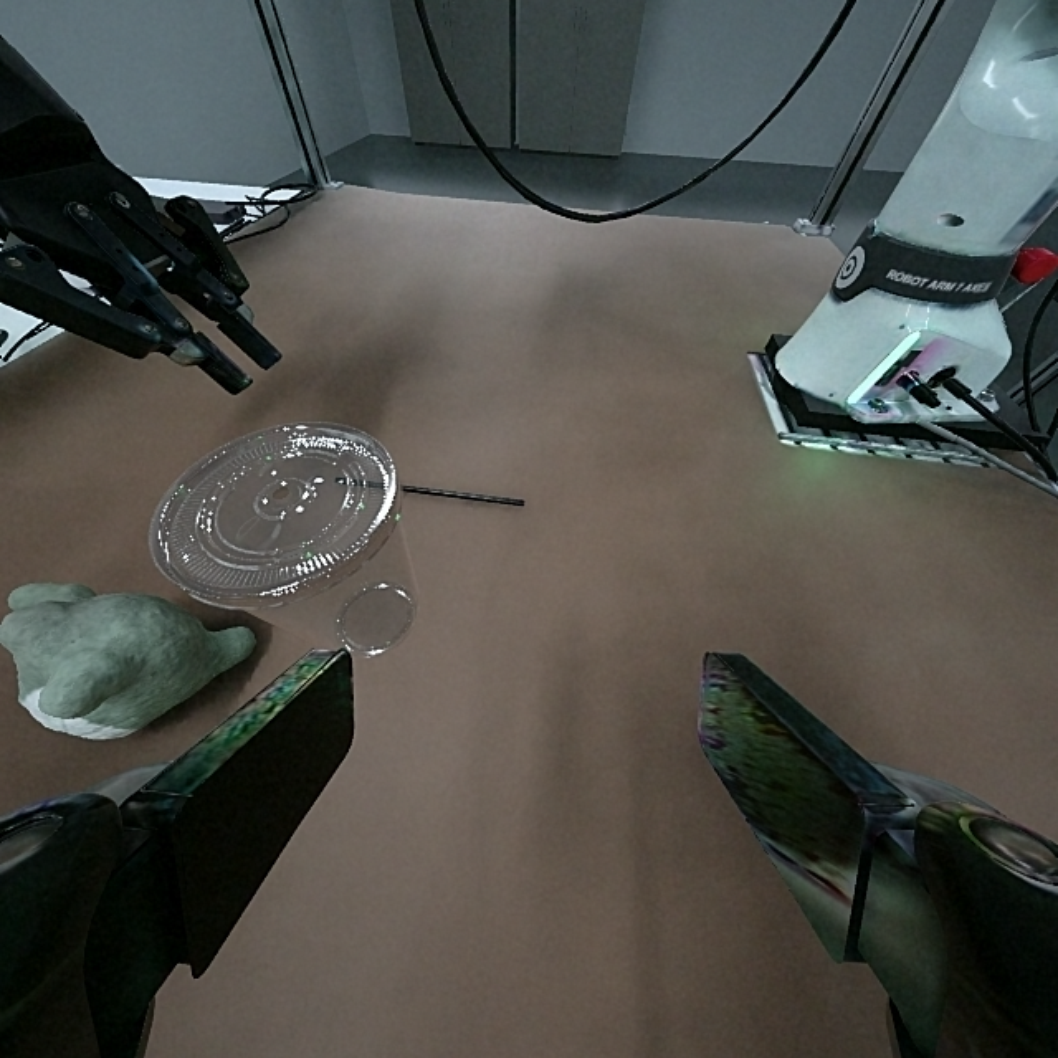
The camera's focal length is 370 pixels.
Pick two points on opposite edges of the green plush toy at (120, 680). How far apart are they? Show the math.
Actual size ≈ 8.5 cm
Edges: (111, 738), (134, 593)
Apparent size = √((134 − 111)² + (738 − 593)²) = 147 px
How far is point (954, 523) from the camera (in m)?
0.357
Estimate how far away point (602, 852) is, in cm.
20.9
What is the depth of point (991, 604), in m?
0.308
